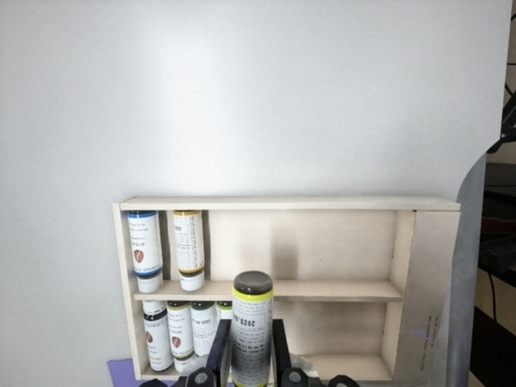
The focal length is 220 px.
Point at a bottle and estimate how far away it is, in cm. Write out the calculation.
Position in the image: (251, 369)
Opposite edges: (231, 328), (272, 329)
Apparent size = √((272 − 231)² + (329 − 328)²) = 41 px
Real size ≈ 2.3 cm
Distance from the camera = focal length × real size ÷ apparent size = 220 × 2.3 ÷ 41 = 12.3 cm
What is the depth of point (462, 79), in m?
0.18
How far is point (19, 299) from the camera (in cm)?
23.3
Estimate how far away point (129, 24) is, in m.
0.18
